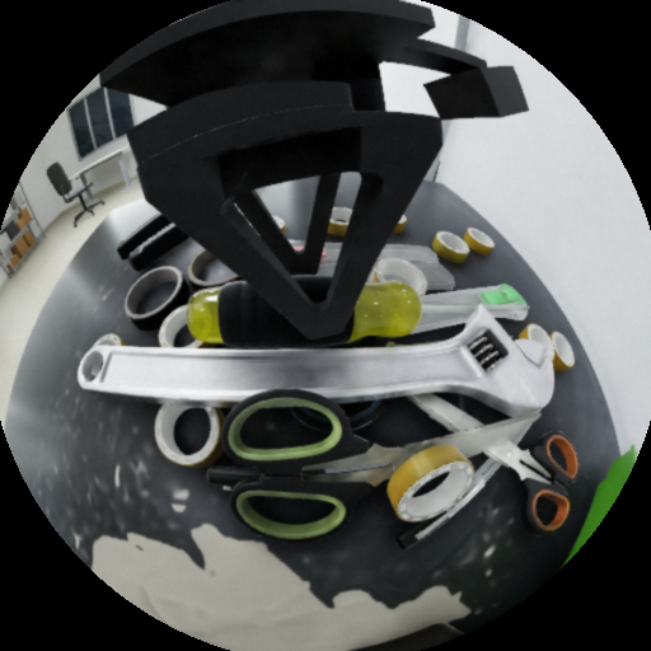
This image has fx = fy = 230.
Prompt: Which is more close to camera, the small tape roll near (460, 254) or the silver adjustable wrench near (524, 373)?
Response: the silver adjustable wrench

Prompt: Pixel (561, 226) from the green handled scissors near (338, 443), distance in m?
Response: 0.315 m

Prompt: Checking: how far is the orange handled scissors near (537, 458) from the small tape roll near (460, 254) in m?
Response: 0.170 m

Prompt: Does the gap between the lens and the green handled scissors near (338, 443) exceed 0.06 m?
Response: yes

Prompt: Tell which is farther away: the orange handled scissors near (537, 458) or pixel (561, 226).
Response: pixel (561, 226)

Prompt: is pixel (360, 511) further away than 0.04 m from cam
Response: yes

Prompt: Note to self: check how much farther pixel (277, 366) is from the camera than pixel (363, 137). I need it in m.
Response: 0.063 m

